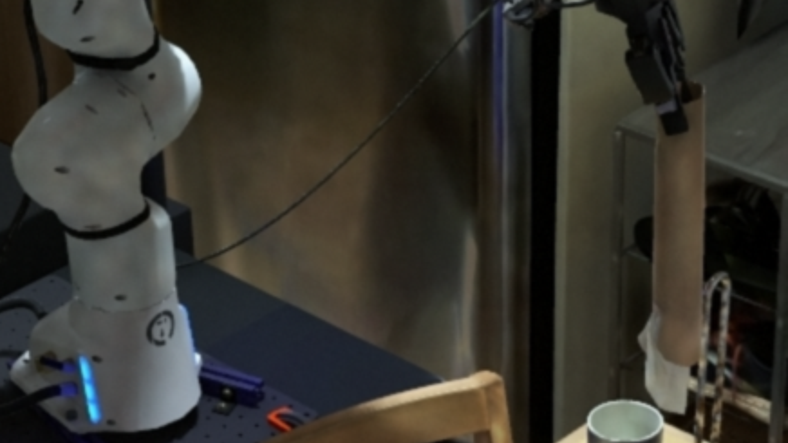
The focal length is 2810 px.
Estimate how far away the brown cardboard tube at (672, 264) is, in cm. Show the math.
Actual span: about 25.9 cm
Edges: (667, 410), (678, 134)
Span in pixels = sqrt((678 - 667)^2 + (410 - 134)^2) = 276 px
Distance from the camera = focal length * actual span / span in pixels = 2810 * 25.9 / 276 = 263.7 cm
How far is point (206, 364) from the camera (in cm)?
311.1
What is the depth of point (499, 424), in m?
2.967
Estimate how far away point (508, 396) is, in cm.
409.4
